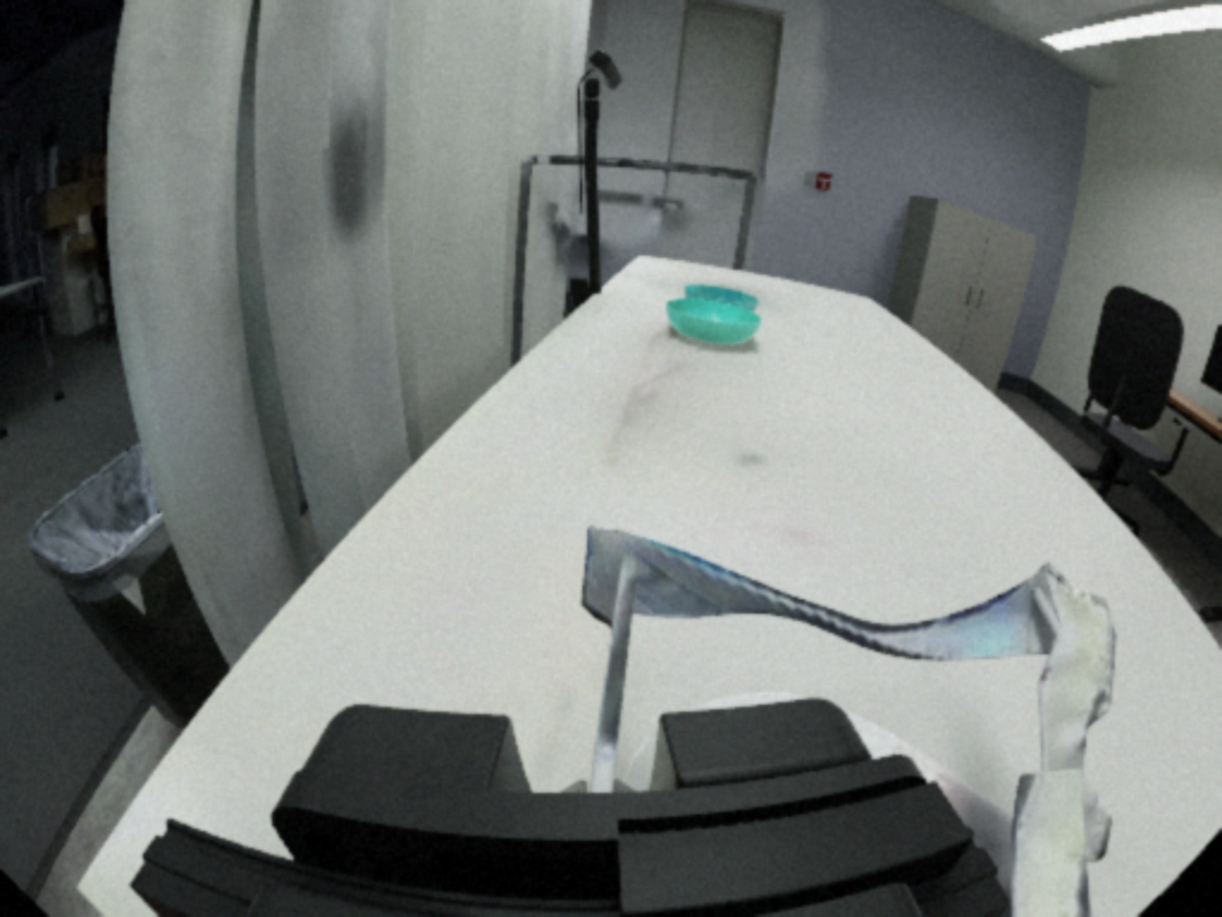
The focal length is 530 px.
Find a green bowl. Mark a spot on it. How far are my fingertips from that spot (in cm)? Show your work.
Where the fingertips would meet: at (597, 790), depth: about 13.8 cm
Green bowl: at (741, 328), depth: about 72.9 cm
Forward = object depth - fingertip depth = 72.9 - 13.8 = 59.1 cm
Right of the fingertips: about 19.1 cm
Down from the fingertips: about -28.6 cm
Distance = sqrt(forward^2 + right^2 + down^2) = sqrt(59.1^2 + 19.1^2 + (-28.6)^2) = 68.4 cm
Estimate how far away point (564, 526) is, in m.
0.347
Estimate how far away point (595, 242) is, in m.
0.944
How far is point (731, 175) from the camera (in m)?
1.519
